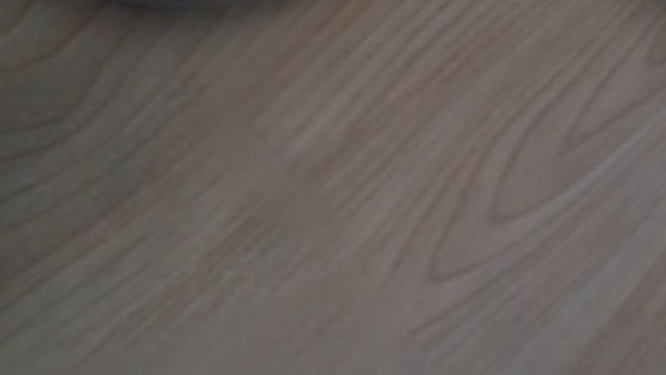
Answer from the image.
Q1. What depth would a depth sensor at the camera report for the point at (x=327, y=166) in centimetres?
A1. It's 29.7 cm away.

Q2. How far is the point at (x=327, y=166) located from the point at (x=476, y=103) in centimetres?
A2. They're about 5.5 cm apart.

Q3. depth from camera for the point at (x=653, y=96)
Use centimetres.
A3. I'd say 35.7 cm.

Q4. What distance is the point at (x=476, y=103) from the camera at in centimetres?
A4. Somewhere near 32.4 cm.

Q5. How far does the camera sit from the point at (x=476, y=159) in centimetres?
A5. It's roughly 31.9 cm from the lens.

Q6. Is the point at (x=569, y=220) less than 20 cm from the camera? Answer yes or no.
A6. No.

